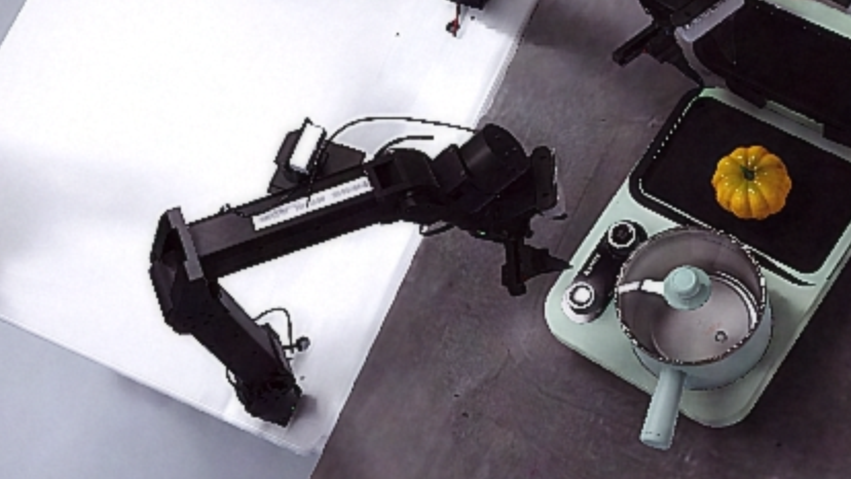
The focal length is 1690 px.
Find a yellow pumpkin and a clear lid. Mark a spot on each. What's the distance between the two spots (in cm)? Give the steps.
Yellow pumpkin: pixel (757, 177), depth ≈ 187.3 cm
Clear lid: pixel (679, 270), depth ≈ 176.5 cm
Offset across the image ≈ 14.8 cm
Depth offset = 187.3 - 176.5 = 10.8 cm
Distance = sqrt(offset across the image^2 + depth offset^2) = sqrt(14.8^2 + 10.8^2) = 18.3 cm
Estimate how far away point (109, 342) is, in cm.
217.6
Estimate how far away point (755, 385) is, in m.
1.819
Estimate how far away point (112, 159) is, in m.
2.293
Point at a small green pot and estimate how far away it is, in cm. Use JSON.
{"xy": [724, 373], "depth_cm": 179.9}
